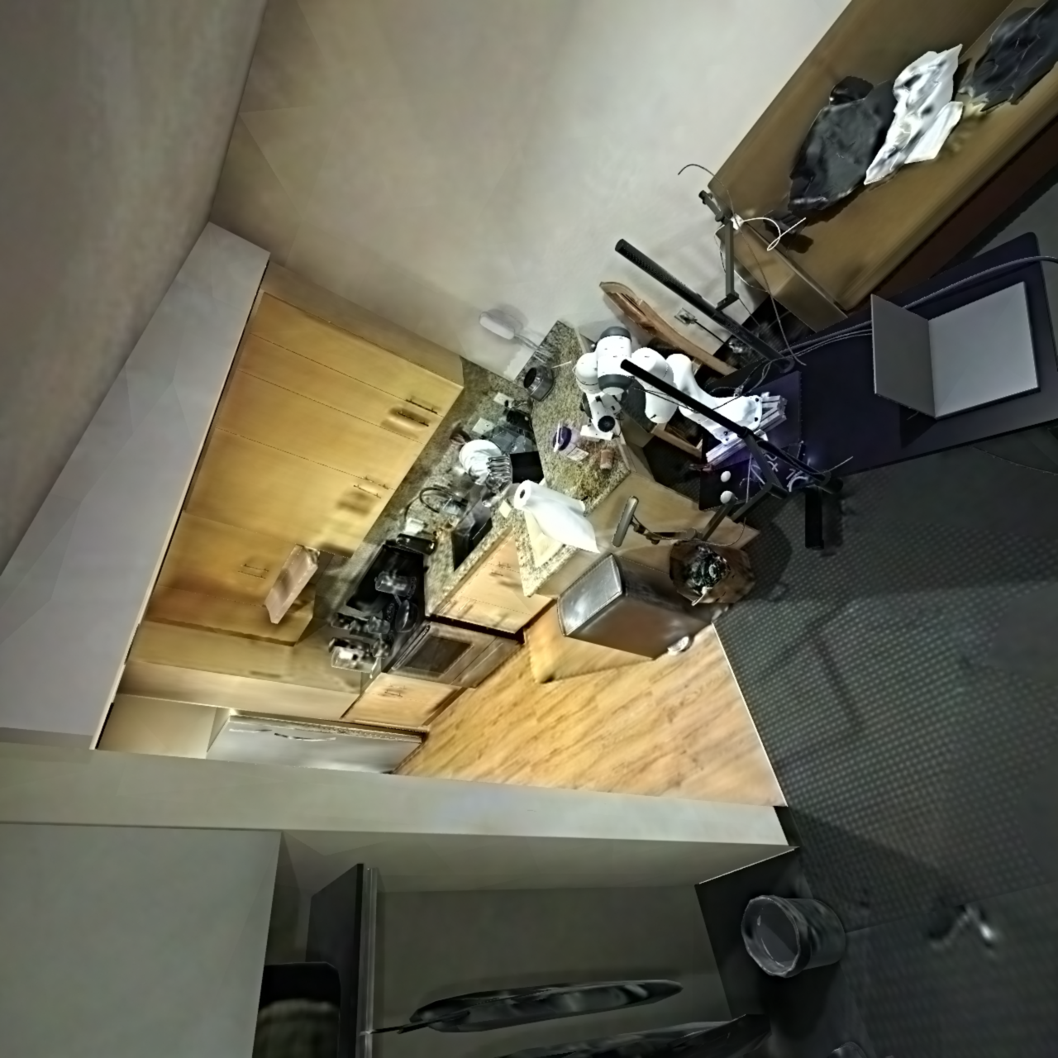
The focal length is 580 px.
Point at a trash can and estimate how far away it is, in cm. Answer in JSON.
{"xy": [649, 602], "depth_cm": 284.0}
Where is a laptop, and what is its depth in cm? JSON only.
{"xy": [984, 340], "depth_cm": 162.8}
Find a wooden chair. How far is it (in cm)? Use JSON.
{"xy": [663, 340], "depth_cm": 313.4}
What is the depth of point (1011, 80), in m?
2.088
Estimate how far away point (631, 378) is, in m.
1.848
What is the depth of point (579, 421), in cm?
290.1
